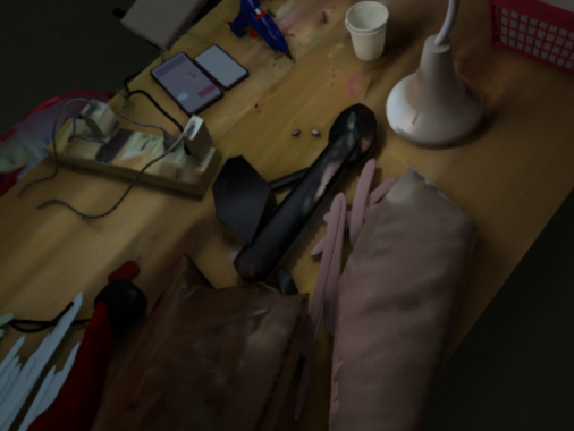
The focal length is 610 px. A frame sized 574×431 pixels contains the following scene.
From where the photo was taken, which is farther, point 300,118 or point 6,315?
point 300,118

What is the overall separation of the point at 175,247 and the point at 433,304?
0.409 meters

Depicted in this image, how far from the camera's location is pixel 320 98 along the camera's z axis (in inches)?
41.82

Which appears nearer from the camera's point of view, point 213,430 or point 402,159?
point 213,430

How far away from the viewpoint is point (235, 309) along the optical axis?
80.9 centimetres

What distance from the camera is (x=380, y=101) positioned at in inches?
40.83

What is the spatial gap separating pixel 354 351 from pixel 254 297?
0.151 metres

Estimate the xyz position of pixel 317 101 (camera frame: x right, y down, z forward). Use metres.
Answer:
(0.052, -0.199, 1.060)

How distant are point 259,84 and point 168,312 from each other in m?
0.463

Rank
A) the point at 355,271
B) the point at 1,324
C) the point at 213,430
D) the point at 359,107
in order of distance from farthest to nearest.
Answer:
the point at 359,107 → the point at 1,324 → the point at 355,271 → the point at 213,430

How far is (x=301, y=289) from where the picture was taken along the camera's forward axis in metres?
0.883

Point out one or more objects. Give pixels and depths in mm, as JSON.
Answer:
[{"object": "black stand", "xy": [243, 214], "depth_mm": 913}, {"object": "pale strips", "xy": [8, 397], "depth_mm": 844}, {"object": "pale bag", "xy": [386, 273], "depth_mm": 794}, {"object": "phone", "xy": [216, 56], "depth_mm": 1143}, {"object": "desk lamp", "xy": [436, 106], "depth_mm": 938}]

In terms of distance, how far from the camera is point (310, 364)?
79.1 centimetres

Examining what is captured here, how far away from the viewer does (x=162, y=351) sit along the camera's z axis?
796mm

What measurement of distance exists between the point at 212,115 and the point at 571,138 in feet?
1.942

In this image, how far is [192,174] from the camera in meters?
0.977

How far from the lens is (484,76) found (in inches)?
40.49

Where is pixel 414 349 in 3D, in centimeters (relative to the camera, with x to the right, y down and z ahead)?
(15.7, 16.6, 74.8)
